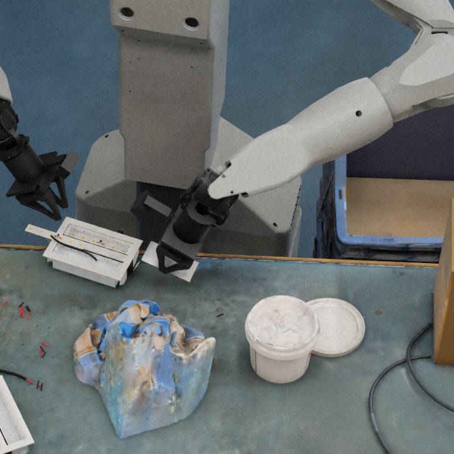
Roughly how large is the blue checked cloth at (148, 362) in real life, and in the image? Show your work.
Actual span ≈ 22.5 cm
Endpoints: (113, 311), (186, 417)
Span in pixels = √((186 − 113)² + (417 − 311)²) = 129 px
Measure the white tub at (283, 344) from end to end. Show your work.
Actual span ≈ 14.9 cm
Endpoints: (276, 295), (292, 381)
Span in pixels = √((292 − 276)² + (381 − 295)²) = 87 px
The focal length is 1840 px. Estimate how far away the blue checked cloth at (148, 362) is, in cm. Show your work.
Distance = focal length × actual span ÷ span in pixels = 1840 × 22.5 ÷ 129 = 320.9 cm
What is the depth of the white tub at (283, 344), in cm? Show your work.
Distance = focal length × actual span ÷ span in pixels = 1840 × 14.9 ÷ 87 = 315.1 cm
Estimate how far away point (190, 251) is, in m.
3.143
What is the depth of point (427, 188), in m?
3.811
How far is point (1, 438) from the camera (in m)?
3.030
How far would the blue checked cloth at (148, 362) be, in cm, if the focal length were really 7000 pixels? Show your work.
Distance = focal length × actual span ÷ span in pixels = 7000 × 22.5 ÷ 129 = 1220.9 cm
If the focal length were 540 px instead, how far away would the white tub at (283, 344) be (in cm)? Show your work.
Distance = focal length × actual span ÷ span in pixels = 540 × 14.9 ÷ 87 = 92.5 cm
